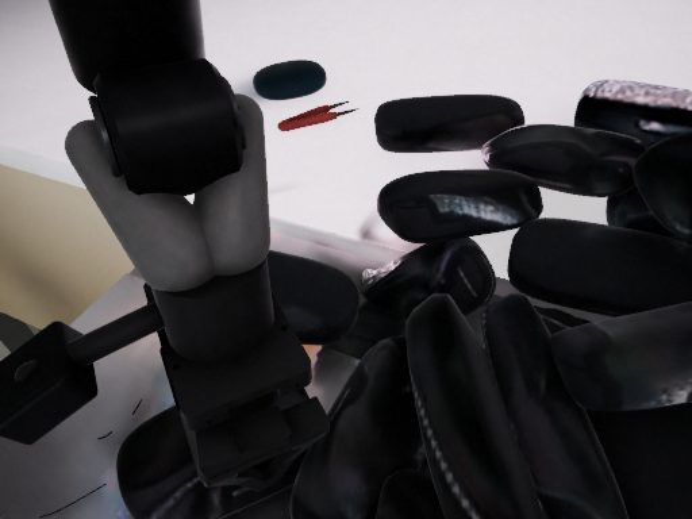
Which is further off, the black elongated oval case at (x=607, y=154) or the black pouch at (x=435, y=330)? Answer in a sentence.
The black elongated oval case is more distant.

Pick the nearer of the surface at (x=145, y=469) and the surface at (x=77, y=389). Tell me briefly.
Should be the surface at (x=77, y=389).

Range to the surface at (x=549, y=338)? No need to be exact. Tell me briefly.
Somewhere near 28 cm.

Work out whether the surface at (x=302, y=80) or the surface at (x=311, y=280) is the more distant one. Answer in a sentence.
The surface at (x=302, y=80) is the more distant one.

